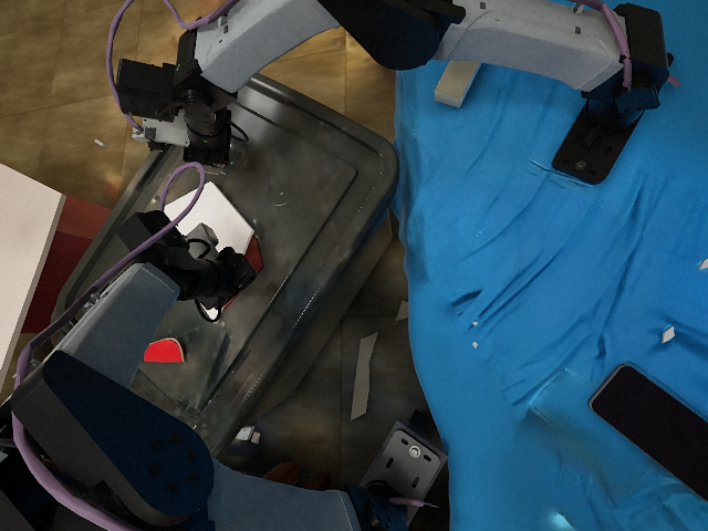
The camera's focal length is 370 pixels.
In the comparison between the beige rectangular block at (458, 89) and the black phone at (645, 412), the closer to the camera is the black phone.
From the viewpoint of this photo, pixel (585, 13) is 36.4 cm away.
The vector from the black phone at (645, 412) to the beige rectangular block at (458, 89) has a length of 50.0 cm.
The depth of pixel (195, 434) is 25.5 cm.
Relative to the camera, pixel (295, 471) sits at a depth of 101.8 cm.
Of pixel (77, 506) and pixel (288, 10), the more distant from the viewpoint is pixel (288, 10).
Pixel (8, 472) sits 22.4 cm from the camera.
